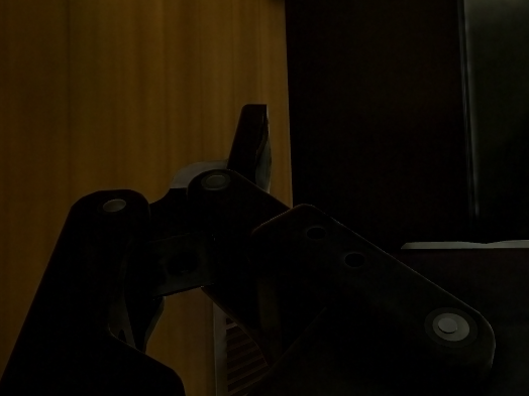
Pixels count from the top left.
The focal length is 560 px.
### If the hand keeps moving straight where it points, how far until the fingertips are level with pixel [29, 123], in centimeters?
29.7 cm

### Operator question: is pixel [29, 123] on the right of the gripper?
no

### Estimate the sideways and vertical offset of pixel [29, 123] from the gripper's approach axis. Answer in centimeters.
28.0 cm left, 14.6 cm down

